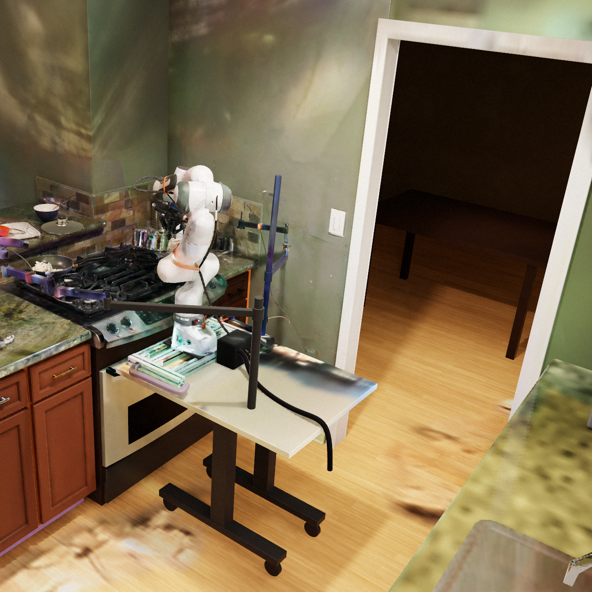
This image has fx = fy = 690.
1. Please compare the glass pot lid at pixel (53, 229) and the counter drawer at pixel (57, 366) and say which is nearer to the camera. Format: JSON
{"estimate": "counter drawer"}
2. What's the distance to pixel (47, 450) from the camera position? Measure in m. Format: JSON
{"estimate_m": 2.72}
3. Depth-wise, which is further back, pixel (188, 354) or pixel (176, 47)? Format: JSON
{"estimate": "pixel (176, 47)"}
4. Camera distance of the cupboard door at pixel (74, 457)? Measure in m. Format: JSON
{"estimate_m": 2.86}
